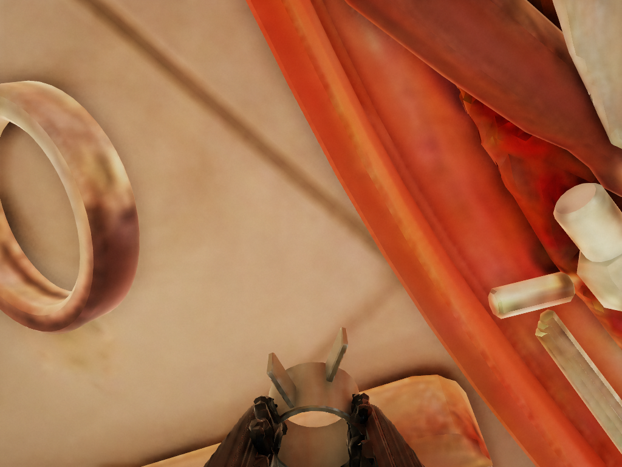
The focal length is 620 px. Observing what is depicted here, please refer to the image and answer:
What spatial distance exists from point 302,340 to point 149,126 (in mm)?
74

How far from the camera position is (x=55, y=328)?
0.140 meters

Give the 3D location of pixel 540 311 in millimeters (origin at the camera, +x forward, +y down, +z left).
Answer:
(175, 22, -65)

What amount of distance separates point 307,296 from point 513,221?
0.195 ft

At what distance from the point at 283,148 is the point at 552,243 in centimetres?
7.3

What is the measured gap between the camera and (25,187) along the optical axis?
0.162 m

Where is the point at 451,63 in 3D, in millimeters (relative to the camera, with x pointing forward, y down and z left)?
(119, -32, -27)

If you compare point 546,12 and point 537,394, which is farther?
point 537,394

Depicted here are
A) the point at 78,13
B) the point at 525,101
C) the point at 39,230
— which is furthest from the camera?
the point at 39,230

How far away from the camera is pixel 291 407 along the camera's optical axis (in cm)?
8.7

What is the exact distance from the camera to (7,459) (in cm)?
19.8

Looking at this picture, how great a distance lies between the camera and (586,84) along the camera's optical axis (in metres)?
0.117

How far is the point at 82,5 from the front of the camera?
144 mm

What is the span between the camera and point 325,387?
90 mm

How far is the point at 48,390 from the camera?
0.188 meters

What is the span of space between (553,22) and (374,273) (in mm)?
78

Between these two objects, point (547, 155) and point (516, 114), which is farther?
point (547, 155)
